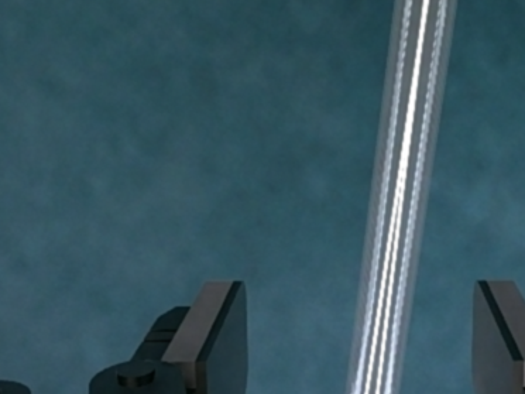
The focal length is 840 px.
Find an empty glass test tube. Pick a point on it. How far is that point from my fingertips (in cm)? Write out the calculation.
Where the fingertips would meet: pixel (359, 340), depth ≈ 15.2 cm
Empty glass test tube: pixel (401, 218), depth ≈ 27.6 cm
Forward = object depth − fingertip depth = 27.6 − 15.2 = 12.4 cm
Right of the fingertips ≈ 1.3 cm
Down from the fingertips ≈ -1.1 cm
Straight-line distance = √(forward² + right² + down²) = √(12.4² + 1.3² + (-1.1)²) = 12.5 cm
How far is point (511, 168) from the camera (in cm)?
29.4
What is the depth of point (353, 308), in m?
0.31
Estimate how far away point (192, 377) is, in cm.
11.9
